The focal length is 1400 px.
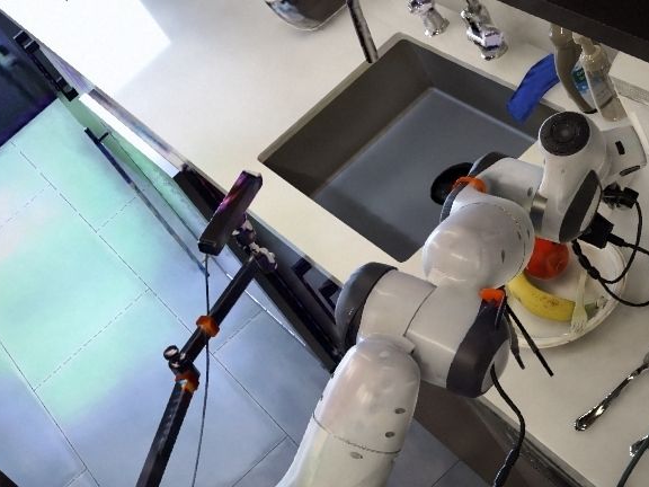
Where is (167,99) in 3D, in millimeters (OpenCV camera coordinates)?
(-359, -328, 3203)

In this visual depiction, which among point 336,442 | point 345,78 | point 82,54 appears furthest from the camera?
point 82,54

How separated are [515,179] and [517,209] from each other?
0.206 metres

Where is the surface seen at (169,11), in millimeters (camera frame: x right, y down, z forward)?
(-386, -577, 3493)

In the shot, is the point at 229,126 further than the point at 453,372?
Yes

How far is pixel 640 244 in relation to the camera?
7.122ft

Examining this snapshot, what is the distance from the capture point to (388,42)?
9.570ft

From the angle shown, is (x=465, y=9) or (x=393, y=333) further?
(x=465, y=9)

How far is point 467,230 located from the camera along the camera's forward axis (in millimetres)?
1661

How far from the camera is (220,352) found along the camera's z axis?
3915 millimetres

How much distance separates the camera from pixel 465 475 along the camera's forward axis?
3.185 metres

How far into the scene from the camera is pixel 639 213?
2.049 metres

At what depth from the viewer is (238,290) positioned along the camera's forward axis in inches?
89.57

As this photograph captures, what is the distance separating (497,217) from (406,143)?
1237mm

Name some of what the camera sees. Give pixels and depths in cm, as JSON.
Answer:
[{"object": "blue sponge", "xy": [519, 99], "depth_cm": 254.2}, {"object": "silver fork", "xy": [585, 422], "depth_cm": 198.7}, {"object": "yellow banana", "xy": [560, 309], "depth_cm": 212.2}]

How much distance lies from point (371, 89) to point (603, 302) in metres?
0.996

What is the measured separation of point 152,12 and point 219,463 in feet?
3.815

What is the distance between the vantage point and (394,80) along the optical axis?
2964 mm
